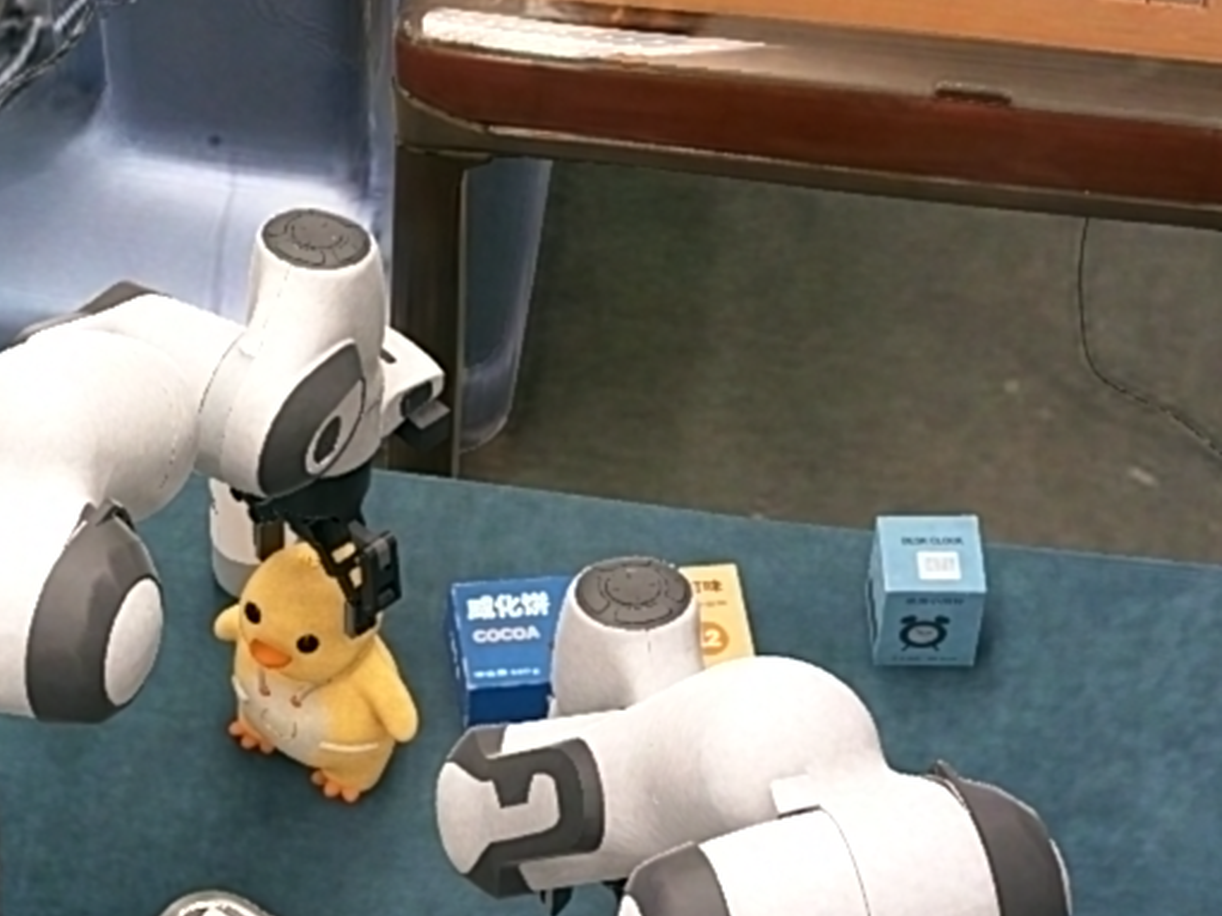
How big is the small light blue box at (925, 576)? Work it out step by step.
True span ≈ 10.8 cm
Endpoints: (925, 516), (925, 664)
Span in the image = 664 - 516 = 148 px
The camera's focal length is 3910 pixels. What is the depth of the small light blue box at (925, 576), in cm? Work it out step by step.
Depth = focal length * true span / span in the image = 3910 * 10.8 / 148 = 285.3 cm
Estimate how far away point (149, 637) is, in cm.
203.1
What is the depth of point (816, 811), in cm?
188.4
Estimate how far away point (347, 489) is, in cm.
254.5
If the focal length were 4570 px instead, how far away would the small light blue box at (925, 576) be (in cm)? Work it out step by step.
Depth = focal length * true span / span in the image = 4570 * 10.8 / 148 = 333.5 cm
